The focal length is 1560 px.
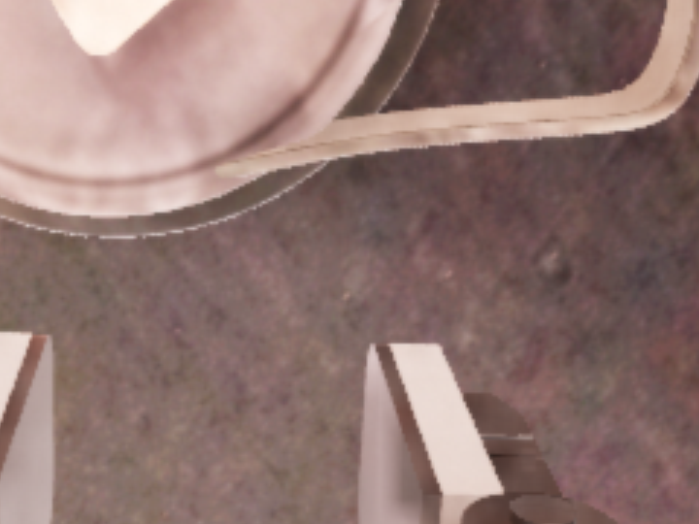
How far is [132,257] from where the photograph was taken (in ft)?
0.914

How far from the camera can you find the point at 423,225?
0.922ft

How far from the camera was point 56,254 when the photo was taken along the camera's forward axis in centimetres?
27.8

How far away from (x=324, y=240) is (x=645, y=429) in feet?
0.232

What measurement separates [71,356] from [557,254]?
0.296 ft

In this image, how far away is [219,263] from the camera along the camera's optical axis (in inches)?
11.03

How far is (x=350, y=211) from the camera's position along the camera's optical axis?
27.9 cm

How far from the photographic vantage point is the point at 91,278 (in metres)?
0.279

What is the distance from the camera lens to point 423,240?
28.2 centimetres

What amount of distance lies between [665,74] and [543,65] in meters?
0.087

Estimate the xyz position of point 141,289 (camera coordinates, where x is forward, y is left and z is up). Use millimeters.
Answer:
(281, 38, -5)

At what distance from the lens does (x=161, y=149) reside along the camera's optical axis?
20.0 cm

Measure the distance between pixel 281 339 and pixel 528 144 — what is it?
0.056 m

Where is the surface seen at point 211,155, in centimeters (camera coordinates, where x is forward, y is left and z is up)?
(20.0, 1.8, 1.4)

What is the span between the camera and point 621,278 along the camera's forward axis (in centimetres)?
28.7

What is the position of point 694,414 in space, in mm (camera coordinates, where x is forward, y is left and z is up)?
(296, -64, -28)
